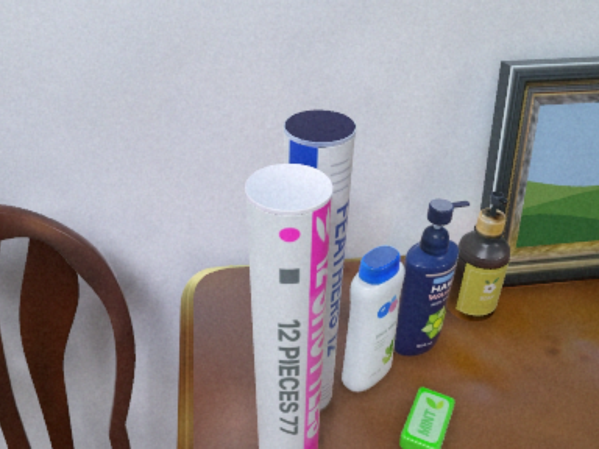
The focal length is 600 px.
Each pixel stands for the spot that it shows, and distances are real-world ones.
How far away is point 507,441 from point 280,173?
18.94 inches

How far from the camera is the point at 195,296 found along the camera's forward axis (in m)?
0.943

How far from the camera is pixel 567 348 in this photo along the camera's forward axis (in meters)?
0.867

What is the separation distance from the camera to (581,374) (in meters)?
0.829

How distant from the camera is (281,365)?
566mm

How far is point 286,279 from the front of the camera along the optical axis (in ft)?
1.638

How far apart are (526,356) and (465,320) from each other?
0.098m

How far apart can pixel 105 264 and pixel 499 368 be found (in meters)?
0.564

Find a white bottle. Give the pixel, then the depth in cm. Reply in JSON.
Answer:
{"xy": [368, 290], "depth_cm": 69.3}

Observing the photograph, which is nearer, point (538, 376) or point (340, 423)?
point (340, 423)

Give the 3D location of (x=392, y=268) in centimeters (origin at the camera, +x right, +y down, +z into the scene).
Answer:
(10.8, 5.2, 69.7)

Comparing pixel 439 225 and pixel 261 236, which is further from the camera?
pixel 439 225

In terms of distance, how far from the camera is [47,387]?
873 mm

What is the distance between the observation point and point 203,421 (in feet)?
2.488

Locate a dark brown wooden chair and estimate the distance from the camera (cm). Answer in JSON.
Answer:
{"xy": [50, 286], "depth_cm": 80.4}

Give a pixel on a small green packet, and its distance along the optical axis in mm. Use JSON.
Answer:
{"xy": [437, 412], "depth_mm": 748}

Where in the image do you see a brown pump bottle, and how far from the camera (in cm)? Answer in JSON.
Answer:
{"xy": [485, 256], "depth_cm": 83.3}

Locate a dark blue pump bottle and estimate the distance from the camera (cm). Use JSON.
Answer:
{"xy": [439, 251], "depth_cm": 74.7}

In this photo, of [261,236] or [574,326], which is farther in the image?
[574,326]

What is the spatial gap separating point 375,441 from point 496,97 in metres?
0.494

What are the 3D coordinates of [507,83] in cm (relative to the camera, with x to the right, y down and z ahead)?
(28.0, -19.0, 80.7)

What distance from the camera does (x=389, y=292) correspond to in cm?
71.2
